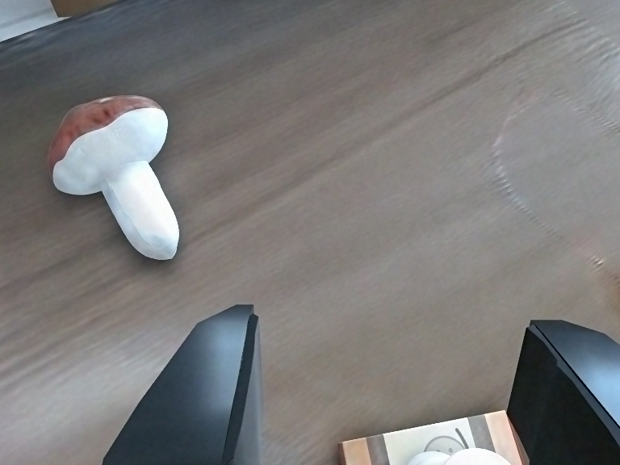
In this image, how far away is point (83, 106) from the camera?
231 mm

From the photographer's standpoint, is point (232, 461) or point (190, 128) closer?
point (232, 461)

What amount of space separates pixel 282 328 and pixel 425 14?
0.226 m

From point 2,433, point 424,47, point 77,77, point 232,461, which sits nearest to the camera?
point 232,461

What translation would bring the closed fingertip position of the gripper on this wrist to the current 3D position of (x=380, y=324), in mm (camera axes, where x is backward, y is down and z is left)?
(-142, 19, -18)

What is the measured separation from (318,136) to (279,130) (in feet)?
0.072

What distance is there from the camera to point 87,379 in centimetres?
22.4

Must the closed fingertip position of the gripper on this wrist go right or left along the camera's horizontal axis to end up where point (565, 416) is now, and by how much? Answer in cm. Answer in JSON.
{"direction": "right", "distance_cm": 2.5}

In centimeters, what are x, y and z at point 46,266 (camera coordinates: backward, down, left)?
(-24.3, 1.6, 12.4)

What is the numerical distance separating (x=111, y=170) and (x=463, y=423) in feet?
0.620

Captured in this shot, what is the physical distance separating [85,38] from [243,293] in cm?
18.2

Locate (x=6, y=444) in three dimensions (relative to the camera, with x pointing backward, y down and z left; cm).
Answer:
(-21.1, 8.7, 12.4)

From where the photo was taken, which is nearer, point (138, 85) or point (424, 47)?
point (138, 85)

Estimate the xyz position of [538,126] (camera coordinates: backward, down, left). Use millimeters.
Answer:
(-306, -63, -136)

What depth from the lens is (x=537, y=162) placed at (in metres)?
0.295

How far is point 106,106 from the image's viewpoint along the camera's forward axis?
0.230m

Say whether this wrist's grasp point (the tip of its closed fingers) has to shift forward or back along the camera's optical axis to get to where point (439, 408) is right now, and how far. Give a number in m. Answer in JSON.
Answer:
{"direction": "forward", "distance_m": 0.129}

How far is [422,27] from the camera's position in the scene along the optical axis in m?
0.331

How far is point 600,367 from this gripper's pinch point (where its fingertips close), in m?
0.038

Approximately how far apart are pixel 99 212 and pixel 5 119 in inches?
3.07

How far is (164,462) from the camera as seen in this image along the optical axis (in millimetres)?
64

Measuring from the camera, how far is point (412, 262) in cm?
26.2

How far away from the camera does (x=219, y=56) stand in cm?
30.5

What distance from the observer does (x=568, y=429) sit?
0.082 metres

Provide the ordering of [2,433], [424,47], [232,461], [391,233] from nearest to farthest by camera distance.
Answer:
1. [232,461]
2. [2,433]
3. [391,233]
4. [424,47]

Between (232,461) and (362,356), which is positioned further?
(362,356)
